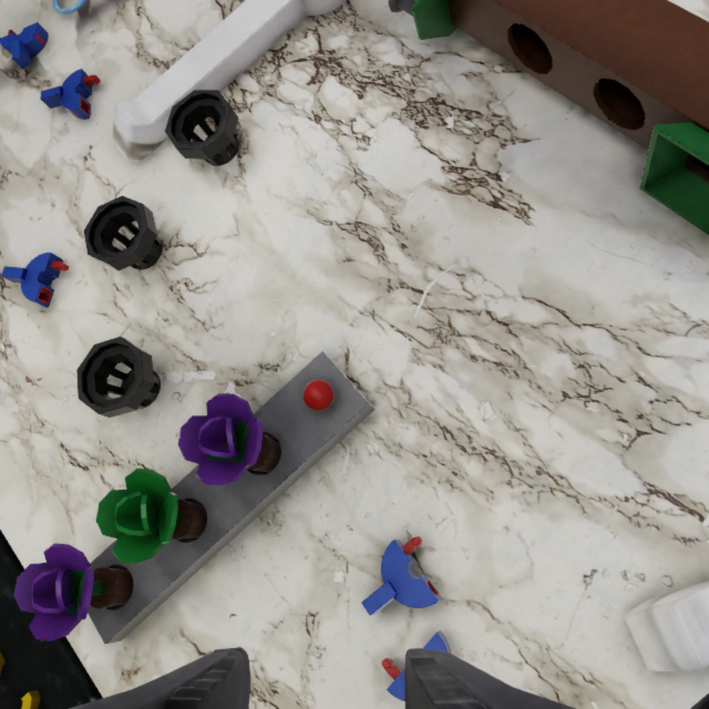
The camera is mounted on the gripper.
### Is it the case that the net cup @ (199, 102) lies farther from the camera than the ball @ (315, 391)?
yes

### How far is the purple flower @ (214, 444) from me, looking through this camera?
The depth is 34.1 cm.

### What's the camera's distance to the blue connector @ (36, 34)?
Approximately 55.1 cm.

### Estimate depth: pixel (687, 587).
32.1 cm.

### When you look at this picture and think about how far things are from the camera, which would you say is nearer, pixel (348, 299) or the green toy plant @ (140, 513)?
The green toy plant @ (140, 513) is closer.

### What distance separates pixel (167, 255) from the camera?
46.6 cm.

